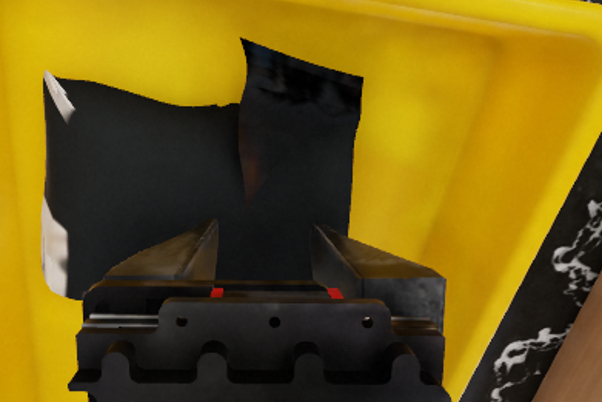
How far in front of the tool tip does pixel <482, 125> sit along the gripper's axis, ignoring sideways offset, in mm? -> 18mm
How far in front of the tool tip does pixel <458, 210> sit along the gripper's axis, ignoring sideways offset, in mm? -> 24mm
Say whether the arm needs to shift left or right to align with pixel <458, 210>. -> right
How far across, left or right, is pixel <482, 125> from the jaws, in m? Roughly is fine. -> right: 0.10m
